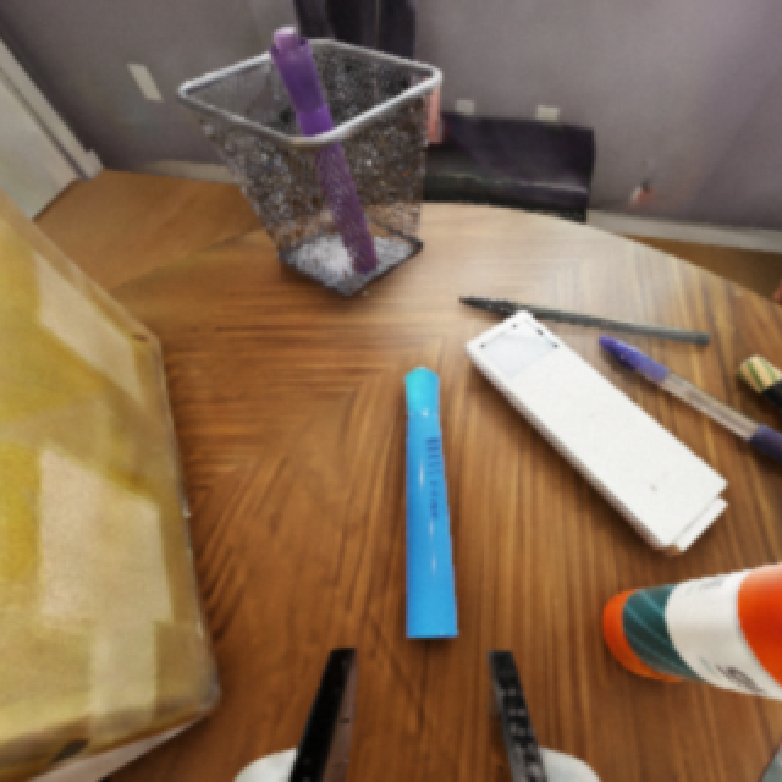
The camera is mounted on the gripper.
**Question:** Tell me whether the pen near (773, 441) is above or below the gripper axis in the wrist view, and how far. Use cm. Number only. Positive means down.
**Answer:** -5.0

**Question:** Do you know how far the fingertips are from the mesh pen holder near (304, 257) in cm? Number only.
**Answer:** 24.9

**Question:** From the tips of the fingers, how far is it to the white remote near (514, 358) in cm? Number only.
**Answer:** 14.4

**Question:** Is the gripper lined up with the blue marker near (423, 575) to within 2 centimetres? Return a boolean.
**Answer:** true

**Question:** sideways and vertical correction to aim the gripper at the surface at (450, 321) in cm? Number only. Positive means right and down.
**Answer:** [1.4, -11.0]

